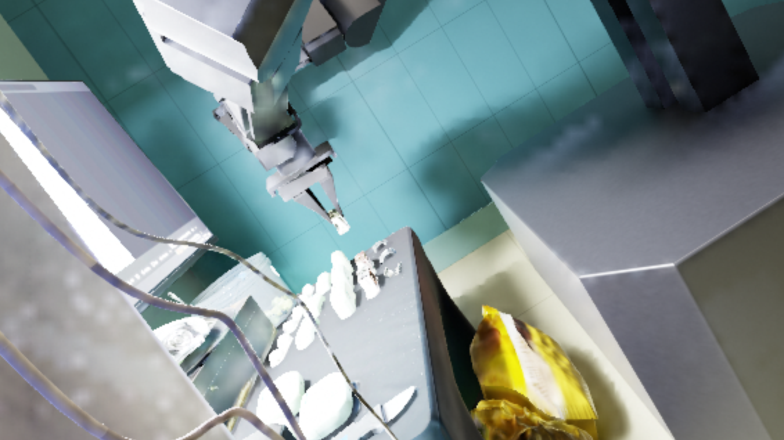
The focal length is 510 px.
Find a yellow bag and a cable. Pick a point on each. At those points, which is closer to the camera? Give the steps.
Yellow bag: at (547, 390), depth ≈ 55.4 cm
Cable: at (317, 330), depth ≈ 29.6 cm
Depths: 29.6 < 55.4
Closer to the camera: cable
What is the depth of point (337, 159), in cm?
124.0
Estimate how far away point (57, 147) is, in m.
0.611
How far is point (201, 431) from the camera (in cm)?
17.6
